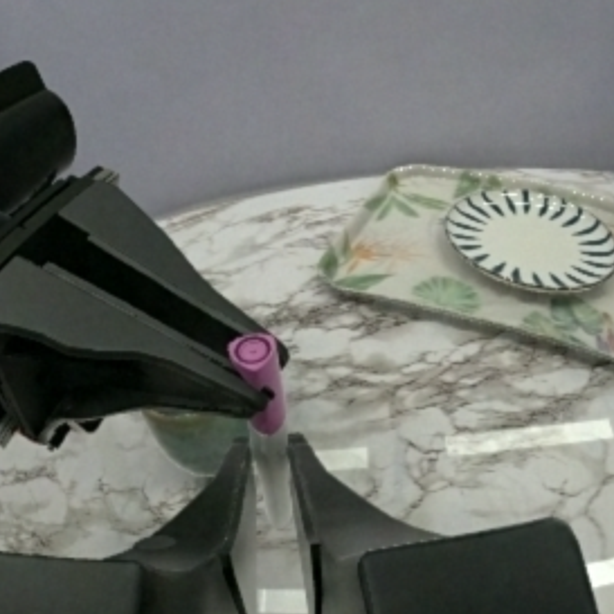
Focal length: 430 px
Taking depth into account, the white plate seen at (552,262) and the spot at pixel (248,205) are 44cm apart.
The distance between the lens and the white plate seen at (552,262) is 41cm.
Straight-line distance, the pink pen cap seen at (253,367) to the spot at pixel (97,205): 7cm.
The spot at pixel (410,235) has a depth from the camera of 50cm.
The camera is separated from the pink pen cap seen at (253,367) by 10cm.
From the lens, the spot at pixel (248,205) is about 66cm away.
